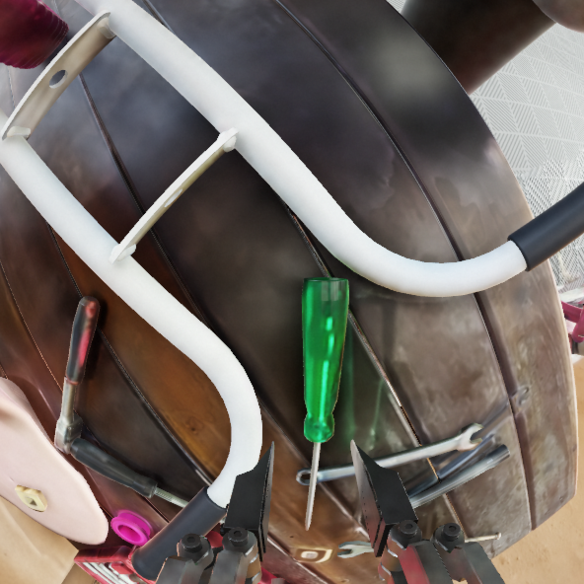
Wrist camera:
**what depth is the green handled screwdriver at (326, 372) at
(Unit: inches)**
About 6.6 inches.

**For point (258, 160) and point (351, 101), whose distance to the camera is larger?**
Point (351, 101) sits farther back.

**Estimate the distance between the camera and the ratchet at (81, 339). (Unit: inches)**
The ratchet at (81, 339) sits about 6.7 inches away.

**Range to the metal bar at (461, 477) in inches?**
It's roughly 7.2 inches from the lens.

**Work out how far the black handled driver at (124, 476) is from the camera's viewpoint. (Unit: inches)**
7.2 inches from the camera.

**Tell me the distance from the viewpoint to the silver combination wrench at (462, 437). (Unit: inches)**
Approximately 7.2 inches.

